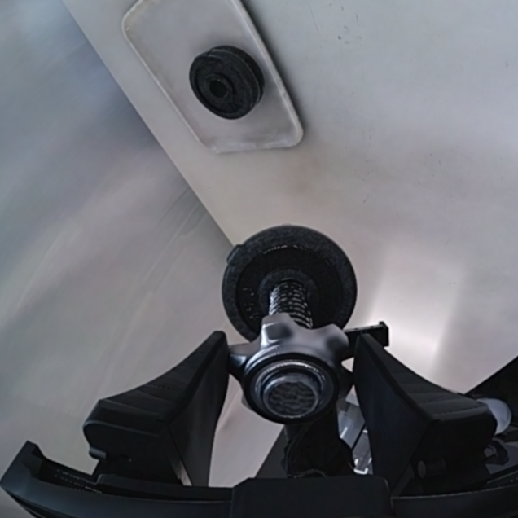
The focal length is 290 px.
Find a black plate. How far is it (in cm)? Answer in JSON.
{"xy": [210, 97], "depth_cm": 29.2}
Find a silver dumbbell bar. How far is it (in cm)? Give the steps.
Location: (291, 392)
Edges: (259, 390), (321, 390)
Size in pixels = 321 - 259 = 62 px
Actual size ≈ 2.3 cm
Depth = focal length · actual size / size in pixels = 290 · 2.3 / 62 = 10.8 cm
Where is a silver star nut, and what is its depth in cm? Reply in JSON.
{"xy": [311, 349], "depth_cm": 10.4}
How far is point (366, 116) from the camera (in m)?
0.262
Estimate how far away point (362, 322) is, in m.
0.779
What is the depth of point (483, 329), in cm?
48.2
